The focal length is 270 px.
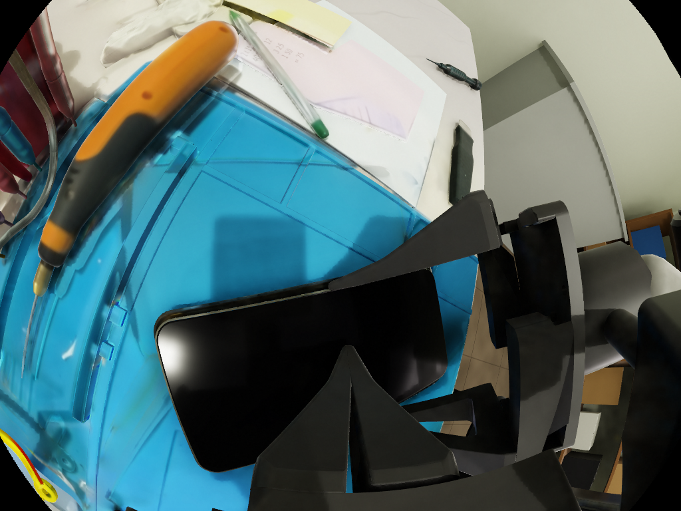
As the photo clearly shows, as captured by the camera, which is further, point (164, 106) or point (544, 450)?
point (164, 106)

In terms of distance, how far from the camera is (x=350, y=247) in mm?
153

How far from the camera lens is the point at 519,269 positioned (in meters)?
0.120

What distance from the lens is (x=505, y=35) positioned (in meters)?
0.747

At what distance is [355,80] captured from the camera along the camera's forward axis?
183mm

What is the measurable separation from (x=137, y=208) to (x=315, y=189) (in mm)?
98

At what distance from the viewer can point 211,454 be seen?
3.29 inches

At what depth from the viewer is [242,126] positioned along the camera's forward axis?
0.134 m

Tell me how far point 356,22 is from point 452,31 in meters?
0.318

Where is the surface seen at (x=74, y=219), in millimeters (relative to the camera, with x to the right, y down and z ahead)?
(-112, -15, 71)

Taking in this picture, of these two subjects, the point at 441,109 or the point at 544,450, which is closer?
the point at 544,450

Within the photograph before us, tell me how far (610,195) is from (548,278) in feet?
4.886

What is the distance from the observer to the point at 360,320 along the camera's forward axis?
0.131 m

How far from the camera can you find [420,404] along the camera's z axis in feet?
0.417

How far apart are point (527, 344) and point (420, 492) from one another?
0.192 feet

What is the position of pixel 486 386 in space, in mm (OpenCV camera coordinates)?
(86, 77, 127)
